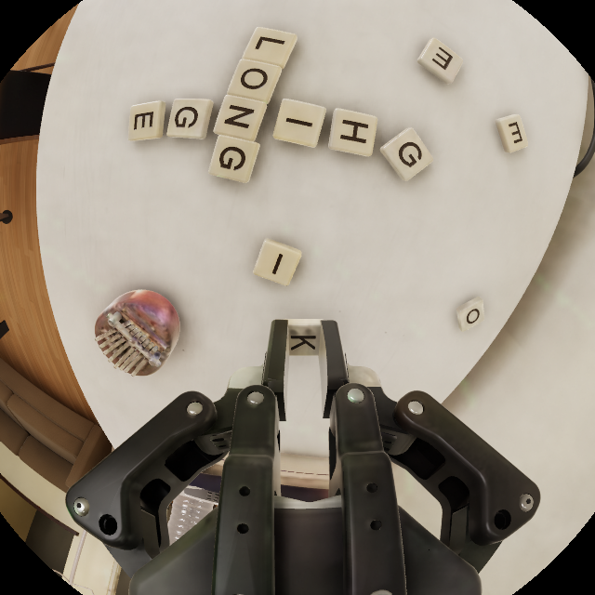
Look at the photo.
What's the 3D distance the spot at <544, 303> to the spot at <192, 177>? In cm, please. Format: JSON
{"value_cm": 28.8}
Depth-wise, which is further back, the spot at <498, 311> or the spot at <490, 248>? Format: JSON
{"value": "spot at <498, 311>"}
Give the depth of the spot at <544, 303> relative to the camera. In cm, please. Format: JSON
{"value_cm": 15.3}
